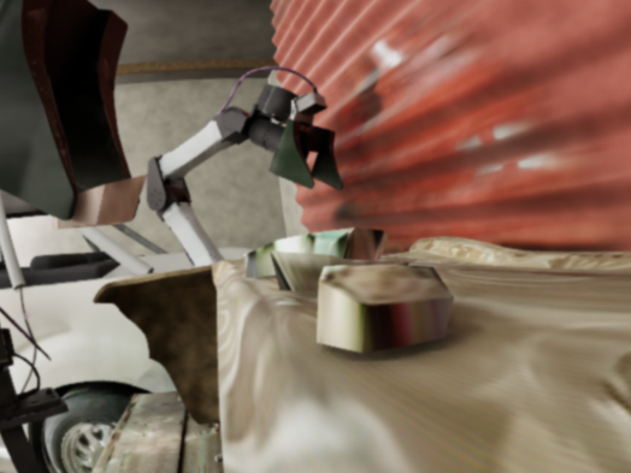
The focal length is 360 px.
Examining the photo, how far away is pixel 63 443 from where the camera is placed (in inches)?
35.32

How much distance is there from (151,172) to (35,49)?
0.711m

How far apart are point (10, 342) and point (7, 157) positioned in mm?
452

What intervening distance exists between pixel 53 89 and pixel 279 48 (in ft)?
3.496

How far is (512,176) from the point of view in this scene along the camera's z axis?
0.382 m

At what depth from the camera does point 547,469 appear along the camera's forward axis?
0.022 m

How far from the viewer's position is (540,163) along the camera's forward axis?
34.6cm

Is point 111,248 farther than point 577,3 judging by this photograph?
Yes

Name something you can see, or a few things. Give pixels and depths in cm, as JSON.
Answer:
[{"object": "pink chip", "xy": [108, 206], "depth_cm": 11.4}, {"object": "chunky chip", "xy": [401, 299], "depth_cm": 6.0}]

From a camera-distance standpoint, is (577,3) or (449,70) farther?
(449,70)

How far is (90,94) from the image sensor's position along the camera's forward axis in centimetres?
15.3

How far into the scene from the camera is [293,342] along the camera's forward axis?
3.01 inches

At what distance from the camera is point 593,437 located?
0.023 meters

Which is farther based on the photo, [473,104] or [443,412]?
[473,104]

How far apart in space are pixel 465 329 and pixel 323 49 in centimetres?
87.2

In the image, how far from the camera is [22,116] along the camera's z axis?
0.102 meters

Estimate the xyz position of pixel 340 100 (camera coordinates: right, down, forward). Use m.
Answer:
(0.054, -0.300, 0.751)

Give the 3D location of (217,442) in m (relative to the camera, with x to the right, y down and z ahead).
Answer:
(-0.119, 0.250, 0.375)
